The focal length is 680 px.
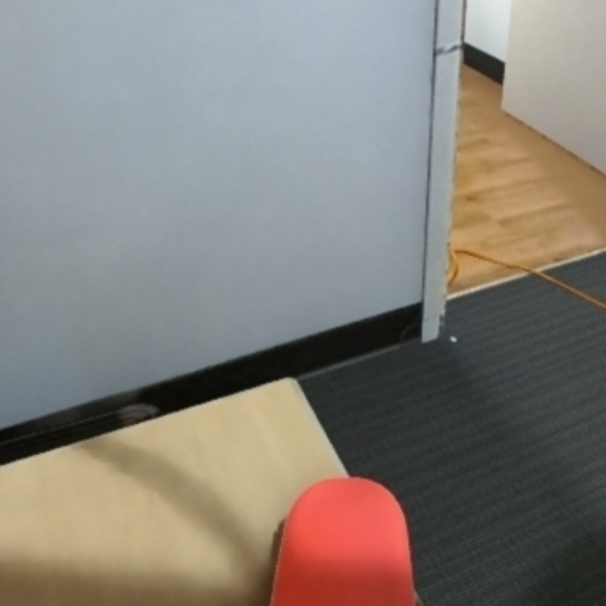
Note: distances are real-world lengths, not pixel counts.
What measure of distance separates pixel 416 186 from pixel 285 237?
0.808ft

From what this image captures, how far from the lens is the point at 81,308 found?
1.07 m

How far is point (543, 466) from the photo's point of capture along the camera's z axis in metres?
1.12

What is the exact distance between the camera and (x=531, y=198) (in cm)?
184.7

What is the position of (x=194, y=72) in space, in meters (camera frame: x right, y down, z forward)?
(-0.158, -0.321, 0.919)

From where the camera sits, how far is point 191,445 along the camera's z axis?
233 millimetres

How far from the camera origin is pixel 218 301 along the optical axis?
1.16 metres

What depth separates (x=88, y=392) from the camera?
1170mm

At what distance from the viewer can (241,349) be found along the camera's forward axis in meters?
1.24

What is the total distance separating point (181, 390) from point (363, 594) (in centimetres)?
110.4

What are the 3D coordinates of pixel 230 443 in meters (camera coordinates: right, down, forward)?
(-0.025, 0.048, 0.232)

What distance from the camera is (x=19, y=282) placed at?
39.49 inches

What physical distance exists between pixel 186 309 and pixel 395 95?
494mm

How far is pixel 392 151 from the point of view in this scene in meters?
1.11

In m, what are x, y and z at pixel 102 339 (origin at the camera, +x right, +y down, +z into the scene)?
(-0.340, 0.059, 1.118)
